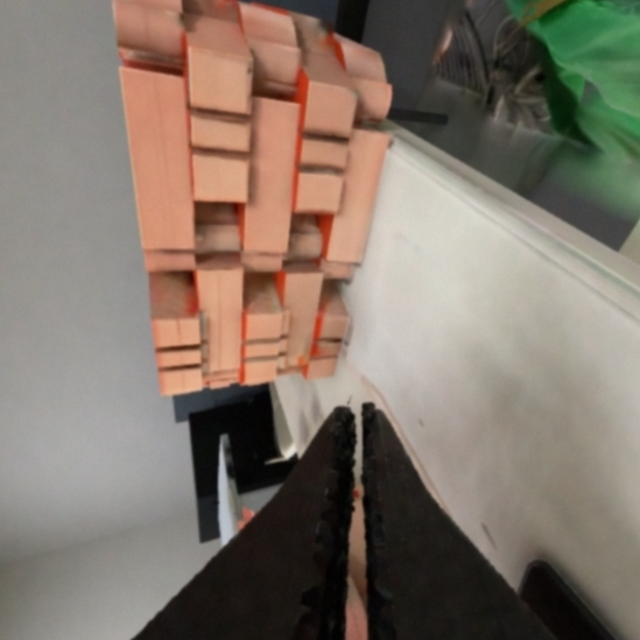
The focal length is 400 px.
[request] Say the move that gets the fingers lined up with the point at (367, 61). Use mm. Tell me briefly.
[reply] 2 mm to the right and 94 mm up, roughly.
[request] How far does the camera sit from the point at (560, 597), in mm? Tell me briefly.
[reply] About 219 mm from the camera.
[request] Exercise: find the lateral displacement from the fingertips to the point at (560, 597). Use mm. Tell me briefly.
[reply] Roughly 112 mm to the right.
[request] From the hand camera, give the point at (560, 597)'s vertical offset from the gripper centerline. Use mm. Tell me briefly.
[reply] Offset is 177 mm down.
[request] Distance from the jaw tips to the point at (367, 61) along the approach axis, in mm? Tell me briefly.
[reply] The point at (367, 61) is 335 mm ahead.
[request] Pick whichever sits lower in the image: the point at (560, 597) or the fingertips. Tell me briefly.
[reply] The point at (560, 597) is lower in the image.
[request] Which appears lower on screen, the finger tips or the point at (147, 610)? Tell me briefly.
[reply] In the picture, the point at (147, 610) appears lower than the finger tips.
